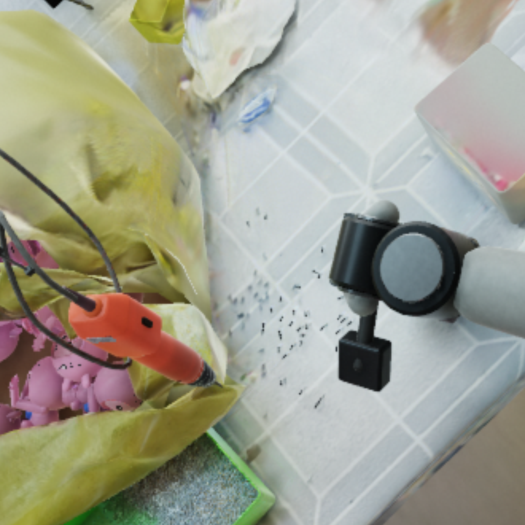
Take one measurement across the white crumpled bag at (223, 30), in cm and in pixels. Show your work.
Physical size ≈ 12.1 cm
Edge pixels: (184, 30), (282, 30)
Size in the image = 282 - 184 = 98 px
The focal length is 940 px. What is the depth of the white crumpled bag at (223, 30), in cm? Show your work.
Distance from the camera = focal length * physical size / size in the image = 940 * 12.1 / 98 = 116.1 cm
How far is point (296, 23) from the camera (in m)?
1.124
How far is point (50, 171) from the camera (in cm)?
88.5
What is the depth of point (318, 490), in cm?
90.9
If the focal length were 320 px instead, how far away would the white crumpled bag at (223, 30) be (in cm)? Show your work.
Distance from the camera = focal length * physical size / size in the image = 320 * 12.1 / 98 = 39.5 cm
